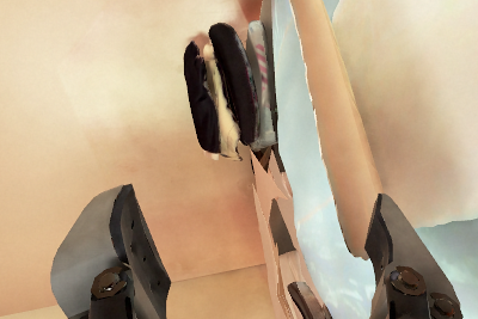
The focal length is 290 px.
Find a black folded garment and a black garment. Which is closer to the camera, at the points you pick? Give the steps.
Black folded garment: at (246, 120), depth ≈ 53.6 cm
Black garment: at (208, 115), depth ≈ 60.5 cm
Comparison: 53.6 < 60.5
Closer to the camera: black folded garment
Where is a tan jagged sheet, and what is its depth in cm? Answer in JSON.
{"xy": [265, 190], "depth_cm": 60.1}
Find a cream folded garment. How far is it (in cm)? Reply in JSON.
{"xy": [226, 132], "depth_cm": 58.8}
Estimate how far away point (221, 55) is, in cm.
55.4
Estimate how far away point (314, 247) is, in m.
0.420
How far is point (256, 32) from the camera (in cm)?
55.0
